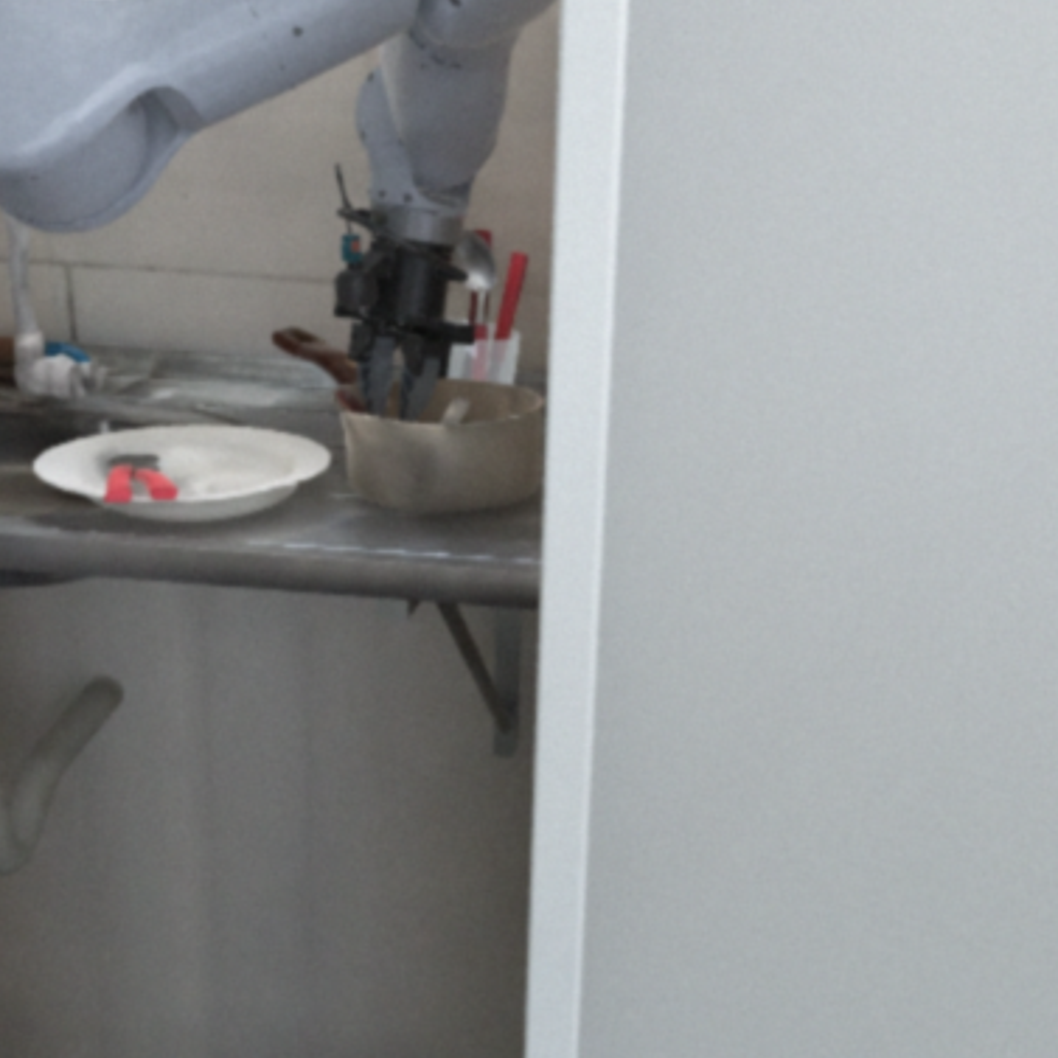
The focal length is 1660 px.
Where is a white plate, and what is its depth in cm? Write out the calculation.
Position in the image: (239, 484)
Opposite edges: (37, 474), (313, 474)
Span in the image = 313 - 37 = 276 px
True span ~ 21.1 cm
Depth = focal length * true span / span in the image = 1660 * 21.1 / 276 = 126.9 cm
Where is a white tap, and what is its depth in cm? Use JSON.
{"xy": [57, 371], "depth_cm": 159.2}
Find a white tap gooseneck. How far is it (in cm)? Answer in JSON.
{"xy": [29, 324], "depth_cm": 158.6}
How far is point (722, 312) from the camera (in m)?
0.927
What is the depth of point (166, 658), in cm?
185.4
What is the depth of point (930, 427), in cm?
94.1
